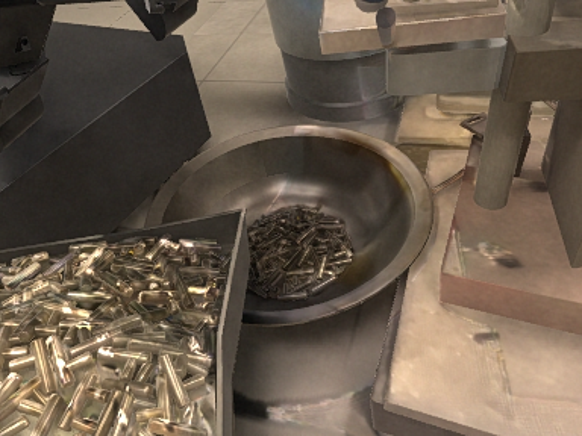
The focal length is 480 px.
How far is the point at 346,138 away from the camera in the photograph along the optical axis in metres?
0.919

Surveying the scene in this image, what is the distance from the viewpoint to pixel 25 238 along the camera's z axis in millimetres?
750

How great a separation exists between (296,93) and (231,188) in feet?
1.192

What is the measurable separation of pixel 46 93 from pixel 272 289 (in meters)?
0.586

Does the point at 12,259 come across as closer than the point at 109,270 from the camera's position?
No

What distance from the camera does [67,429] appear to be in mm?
379

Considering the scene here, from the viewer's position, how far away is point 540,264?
590 millimetres

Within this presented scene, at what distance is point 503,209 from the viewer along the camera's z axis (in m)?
0.658

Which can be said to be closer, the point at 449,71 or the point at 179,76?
the point at 449,71

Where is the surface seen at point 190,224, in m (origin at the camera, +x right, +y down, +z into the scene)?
(-0.127, 0.009, 0.601)

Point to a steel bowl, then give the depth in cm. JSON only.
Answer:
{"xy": [319, 161], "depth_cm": 95.3}

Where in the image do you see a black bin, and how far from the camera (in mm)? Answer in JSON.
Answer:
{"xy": [209, 226], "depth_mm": 605}

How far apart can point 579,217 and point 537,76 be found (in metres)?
0.172

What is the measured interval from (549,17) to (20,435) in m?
0.610

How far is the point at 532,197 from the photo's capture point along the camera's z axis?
2.193 ft

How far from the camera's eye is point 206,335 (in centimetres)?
46.8

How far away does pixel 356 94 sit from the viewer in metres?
1.099

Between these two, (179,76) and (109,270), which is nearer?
(109,270)

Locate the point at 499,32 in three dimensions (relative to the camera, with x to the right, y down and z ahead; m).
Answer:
(0.185, -0.165, 0.441)
